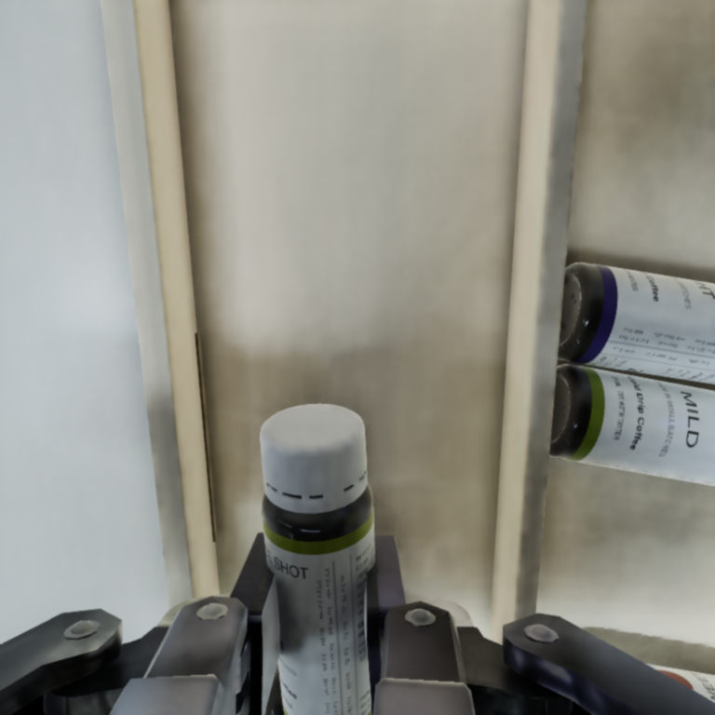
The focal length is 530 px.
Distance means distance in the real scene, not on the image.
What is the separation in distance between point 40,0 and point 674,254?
0.542 feet

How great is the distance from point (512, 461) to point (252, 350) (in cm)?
7.3

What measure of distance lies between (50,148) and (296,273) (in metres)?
0.067

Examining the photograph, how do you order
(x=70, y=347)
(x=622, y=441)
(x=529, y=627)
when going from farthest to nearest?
(x=70, y=347), (x=622, y=441), (x=529, y=627)

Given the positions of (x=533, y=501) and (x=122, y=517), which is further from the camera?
(x=122, y=517)

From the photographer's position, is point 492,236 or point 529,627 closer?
point 529,627

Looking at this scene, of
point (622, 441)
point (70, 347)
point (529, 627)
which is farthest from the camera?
point (70, 347)

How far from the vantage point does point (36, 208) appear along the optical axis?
13.4 centimetres

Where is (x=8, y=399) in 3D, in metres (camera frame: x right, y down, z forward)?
(-0.095, 0.012, 0.146)

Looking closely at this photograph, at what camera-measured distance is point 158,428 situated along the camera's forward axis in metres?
0.120

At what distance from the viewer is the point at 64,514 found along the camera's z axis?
0.155 m

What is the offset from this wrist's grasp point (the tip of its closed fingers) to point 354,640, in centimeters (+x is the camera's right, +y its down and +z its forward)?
(0.7, 0.6, -2.1)

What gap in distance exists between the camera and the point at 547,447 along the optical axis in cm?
12.2

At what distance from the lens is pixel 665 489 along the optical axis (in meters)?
0.154

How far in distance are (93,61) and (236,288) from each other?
62 millimetres

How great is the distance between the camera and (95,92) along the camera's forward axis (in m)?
0.128

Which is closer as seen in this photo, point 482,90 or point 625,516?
point 482,90

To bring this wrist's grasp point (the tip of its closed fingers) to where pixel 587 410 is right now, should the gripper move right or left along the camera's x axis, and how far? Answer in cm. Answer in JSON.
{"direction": "right", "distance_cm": 6.0}

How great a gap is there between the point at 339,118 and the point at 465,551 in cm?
12.4

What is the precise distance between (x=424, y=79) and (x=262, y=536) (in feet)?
0.380

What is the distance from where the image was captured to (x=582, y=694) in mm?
73

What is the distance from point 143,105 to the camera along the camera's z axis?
0.104 meters

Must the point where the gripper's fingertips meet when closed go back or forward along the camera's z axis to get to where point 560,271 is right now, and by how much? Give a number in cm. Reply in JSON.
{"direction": "back", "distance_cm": 2.3}

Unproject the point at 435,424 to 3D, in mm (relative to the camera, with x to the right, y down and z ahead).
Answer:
(21, 19, 148)

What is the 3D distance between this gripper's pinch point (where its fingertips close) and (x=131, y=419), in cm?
6.8

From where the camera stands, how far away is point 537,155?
0.115 meters

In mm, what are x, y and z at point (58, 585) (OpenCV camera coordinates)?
(-90, 68, 160)
